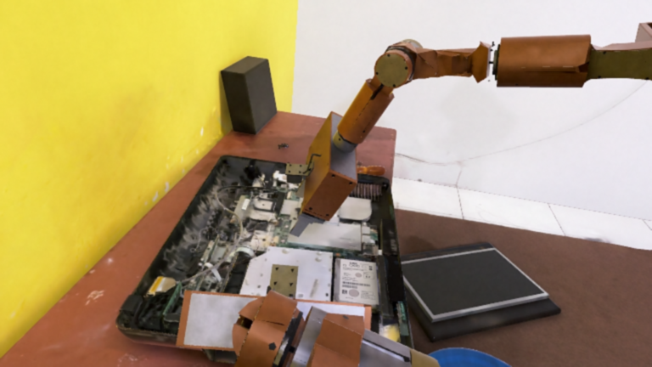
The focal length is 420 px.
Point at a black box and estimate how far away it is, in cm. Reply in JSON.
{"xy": [253, 89], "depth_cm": 110.2}
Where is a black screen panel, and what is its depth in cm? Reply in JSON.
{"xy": [494, 294], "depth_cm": 134.2}
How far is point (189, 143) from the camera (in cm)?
96.6
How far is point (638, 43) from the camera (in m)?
0.466
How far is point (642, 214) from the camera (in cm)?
190.3
